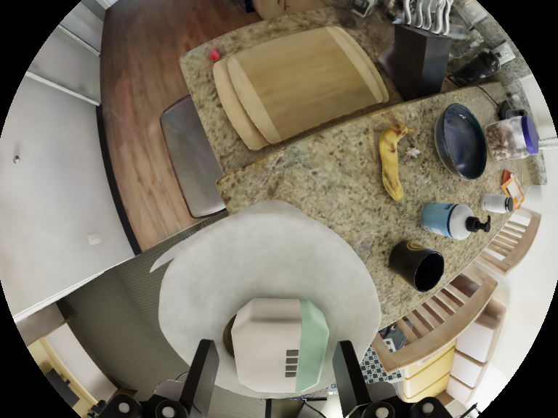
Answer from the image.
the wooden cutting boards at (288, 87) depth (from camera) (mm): 426
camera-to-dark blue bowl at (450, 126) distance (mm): 340
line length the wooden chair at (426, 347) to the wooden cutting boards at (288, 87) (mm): 791
